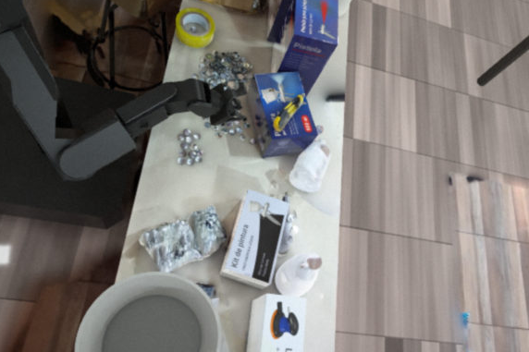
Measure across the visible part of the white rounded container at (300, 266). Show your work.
Real span ~ 9.0 cm
Edges: (286, 261), (311, 286)
Apparent span = sqrt((311 - 286)**2 + (286 - 261)**2) = 35 px
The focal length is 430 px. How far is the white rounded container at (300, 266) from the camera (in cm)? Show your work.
Depth = focal length * real span / apparent span = 430 * 9.0 / 35 = 110.6 cm
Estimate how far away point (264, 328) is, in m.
0.97
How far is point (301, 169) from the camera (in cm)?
123.2
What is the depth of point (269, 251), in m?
1.11
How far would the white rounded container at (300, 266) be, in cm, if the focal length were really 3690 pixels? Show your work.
Depth = focal length * real span / apparent span = 3690 * 9.0 / 35 = 948.9 cm
